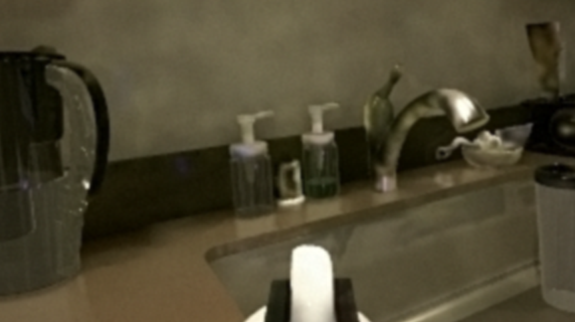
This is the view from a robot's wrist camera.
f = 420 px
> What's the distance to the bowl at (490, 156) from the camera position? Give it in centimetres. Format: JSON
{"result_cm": 82.7}
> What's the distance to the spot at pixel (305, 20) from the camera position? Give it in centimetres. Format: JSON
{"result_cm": 75.8}
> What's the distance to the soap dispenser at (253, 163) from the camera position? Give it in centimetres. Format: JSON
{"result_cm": 65.8}
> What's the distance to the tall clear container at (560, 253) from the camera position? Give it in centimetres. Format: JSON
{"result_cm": 71.8}
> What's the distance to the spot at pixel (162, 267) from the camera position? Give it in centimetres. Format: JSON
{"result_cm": 52.9}
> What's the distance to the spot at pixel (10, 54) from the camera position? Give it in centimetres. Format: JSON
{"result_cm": 43.6}
